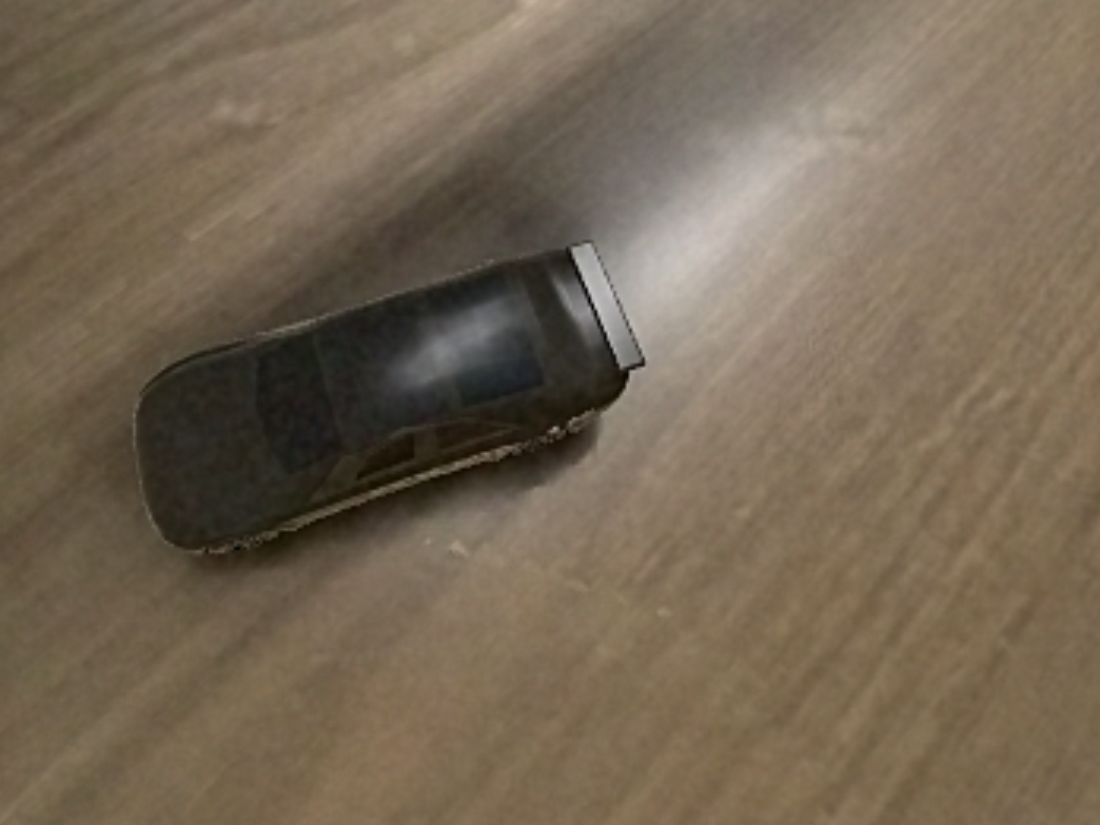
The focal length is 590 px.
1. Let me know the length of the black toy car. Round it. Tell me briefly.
Maybe 7 centimeters.
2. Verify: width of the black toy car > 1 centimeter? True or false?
True.
